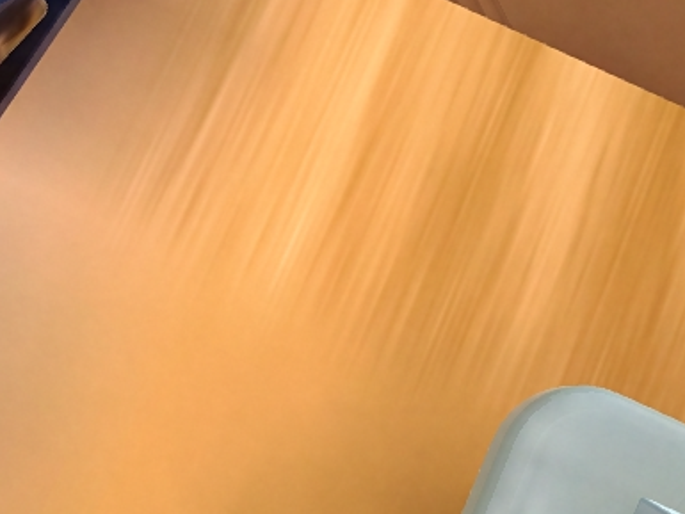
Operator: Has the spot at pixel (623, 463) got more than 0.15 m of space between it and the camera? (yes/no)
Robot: yes
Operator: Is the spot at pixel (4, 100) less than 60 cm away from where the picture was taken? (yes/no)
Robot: yes
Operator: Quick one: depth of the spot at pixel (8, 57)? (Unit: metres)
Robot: approximately 0.306 m
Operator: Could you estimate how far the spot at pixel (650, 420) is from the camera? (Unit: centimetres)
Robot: approximately 23.6 cm
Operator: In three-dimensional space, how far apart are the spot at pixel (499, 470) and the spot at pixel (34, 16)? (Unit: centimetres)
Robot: approximately 15.7 cm
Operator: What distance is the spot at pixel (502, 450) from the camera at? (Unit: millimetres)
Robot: approximately 234 mm
